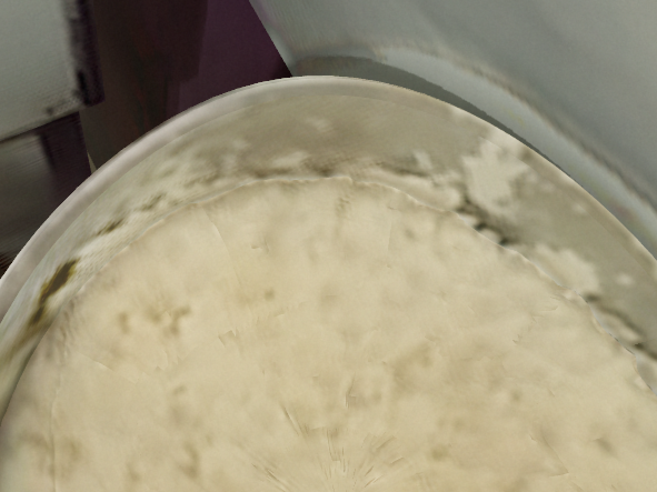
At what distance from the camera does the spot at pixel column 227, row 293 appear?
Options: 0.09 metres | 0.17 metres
0.17 metres
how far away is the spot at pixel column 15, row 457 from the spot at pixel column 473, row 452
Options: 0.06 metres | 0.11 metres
0.11 metres
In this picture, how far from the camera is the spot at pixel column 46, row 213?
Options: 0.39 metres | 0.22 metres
0.39 metres
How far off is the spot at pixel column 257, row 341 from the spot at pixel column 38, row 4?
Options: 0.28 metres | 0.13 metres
0.13 metres
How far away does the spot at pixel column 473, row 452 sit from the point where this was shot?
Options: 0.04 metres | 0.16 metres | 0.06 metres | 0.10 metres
0.16 metres
